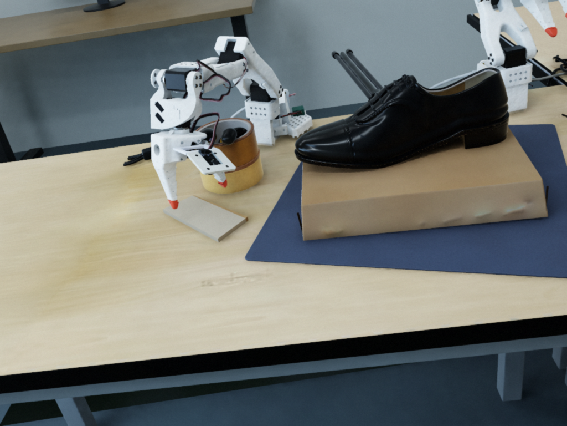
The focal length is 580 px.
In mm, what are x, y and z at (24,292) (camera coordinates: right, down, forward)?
(-322, 99, 716)

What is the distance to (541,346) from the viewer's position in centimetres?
60.0

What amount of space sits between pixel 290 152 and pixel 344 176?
235mm

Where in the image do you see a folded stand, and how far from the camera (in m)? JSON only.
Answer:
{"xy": [367, 90], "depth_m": 1.097}

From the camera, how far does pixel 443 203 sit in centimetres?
67.6

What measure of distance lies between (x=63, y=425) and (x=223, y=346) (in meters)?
1.135

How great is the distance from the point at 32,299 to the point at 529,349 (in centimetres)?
57.2

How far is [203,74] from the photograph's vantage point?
730 mm

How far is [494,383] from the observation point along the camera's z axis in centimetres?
140.6

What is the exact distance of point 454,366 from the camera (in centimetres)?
146.8

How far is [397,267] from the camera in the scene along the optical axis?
2.103 ft

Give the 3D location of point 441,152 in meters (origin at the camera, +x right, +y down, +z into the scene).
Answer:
(0.205, -0.079, 0.750)

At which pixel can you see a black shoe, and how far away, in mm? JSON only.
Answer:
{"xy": [352, 140], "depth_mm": 726}

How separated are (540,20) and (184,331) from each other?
2.044 ft

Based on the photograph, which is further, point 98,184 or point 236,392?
point 236,392

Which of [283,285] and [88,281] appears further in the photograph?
[88,281]

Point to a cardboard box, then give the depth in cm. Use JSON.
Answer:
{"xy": [431, 178], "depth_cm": 69.4}

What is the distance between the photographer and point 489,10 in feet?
3.052

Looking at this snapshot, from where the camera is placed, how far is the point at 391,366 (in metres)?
1.502

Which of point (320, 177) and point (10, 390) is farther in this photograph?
point (320, 177)
